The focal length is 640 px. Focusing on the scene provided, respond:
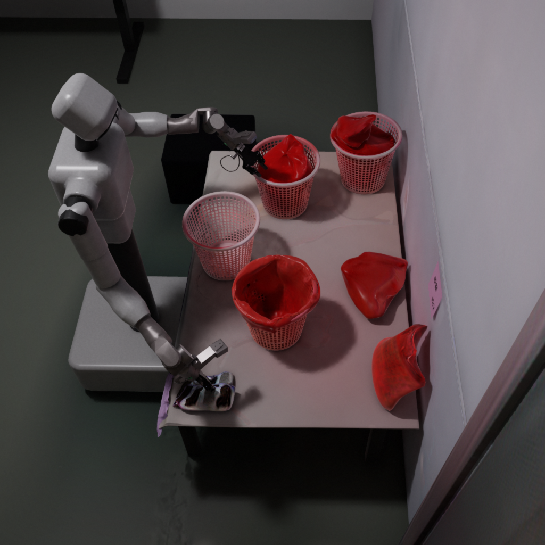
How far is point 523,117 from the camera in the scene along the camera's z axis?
1.279 m

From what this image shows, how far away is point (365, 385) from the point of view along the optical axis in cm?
230.5

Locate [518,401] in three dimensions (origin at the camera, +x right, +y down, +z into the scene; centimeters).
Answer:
(44.9, 23.6, 117.4)

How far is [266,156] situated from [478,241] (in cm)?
126.8

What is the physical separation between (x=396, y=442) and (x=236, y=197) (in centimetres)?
120.0

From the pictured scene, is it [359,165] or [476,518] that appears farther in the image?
[359,165]

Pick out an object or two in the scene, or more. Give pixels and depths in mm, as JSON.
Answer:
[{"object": "lined pink basket", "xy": [274, 299], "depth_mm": 2465}, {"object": "red bag", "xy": [374, 274], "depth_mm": 2510}]

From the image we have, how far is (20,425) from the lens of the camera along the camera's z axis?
2.743 m

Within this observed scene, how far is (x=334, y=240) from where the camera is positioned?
8.926 feet

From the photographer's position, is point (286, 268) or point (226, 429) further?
point (226, 429)

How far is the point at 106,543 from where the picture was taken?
2.451 meters

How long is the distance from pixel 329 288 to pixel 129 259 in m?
0.793

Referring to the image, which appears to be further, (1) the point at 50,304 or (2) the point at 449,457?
(1) the point at 50,304

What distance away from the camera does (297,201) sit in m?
2.712

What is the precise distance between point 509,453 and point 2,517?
6.836 feet

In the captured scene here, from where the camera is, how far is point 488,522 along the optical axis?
1.322m

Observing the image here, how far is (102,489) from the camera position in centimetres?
257.4

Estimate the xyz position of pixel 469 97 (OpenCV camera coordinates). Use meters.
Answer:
(0.524, -0.468, 1.716)
